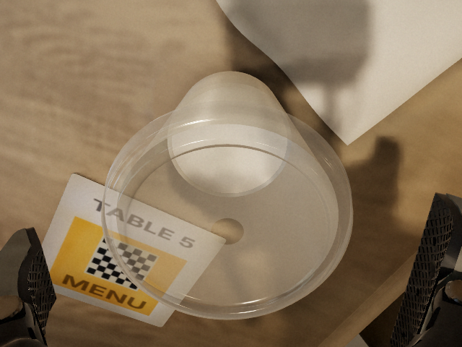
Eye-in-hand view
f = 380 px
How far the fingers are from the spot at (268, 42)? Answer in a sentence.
The gap from the gripper tips to the spot at (268, 42) is around 11.2 cm.

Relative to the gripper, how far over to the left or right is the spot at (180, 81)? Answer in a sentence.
The horizontal offset in the image from the tool tip to the spot at (180, 81) is 2.9 cm left.

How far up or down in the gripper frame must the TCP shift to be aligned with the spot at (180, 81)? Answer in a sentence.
The TCP, moving up or down in the tool frame to center on the spot at (180, 81), needs to go 2.2 cm up.

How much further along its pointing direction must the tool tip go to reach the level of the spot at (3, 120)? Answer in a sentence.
Depth-wise, along the approach, the spot at (3, 120) lies in front of the fingers by 10.4 cm.

